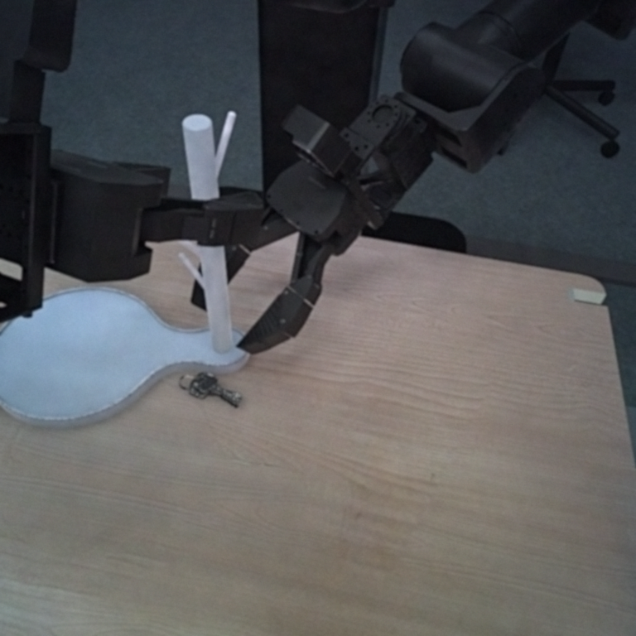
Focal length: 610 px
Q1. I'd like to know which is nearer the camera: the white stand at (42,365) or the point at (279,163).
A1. The white stand at (42,365)

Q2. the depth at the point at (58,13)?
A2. Roughly 0.27 m

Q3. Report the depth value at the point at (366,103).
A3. Roughly 0.80 m

